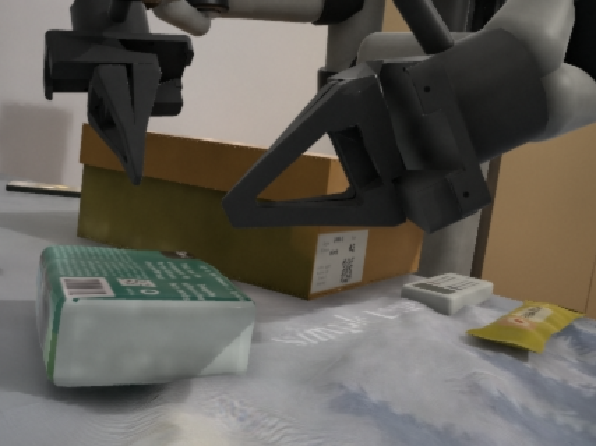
the smartphone at <73, 193> depth from viewpoint:
0.97 metres
dist the smartphone at <73, 193> to the green white package at <190, 319>:
0.73 metres
measured depth of the green white package at <190, 319>:
0.31 metres
the surface at <130, 99> distance from lens:
0.44 metres
the surface at <148, 78> camera range:
0.44 metres
depth reading for the yellow snack packet at <539, 326>:
0.48 metres
3D dist the yellow snack packet at <539, 326> to the surface at <130, 99>:
0.34 metres
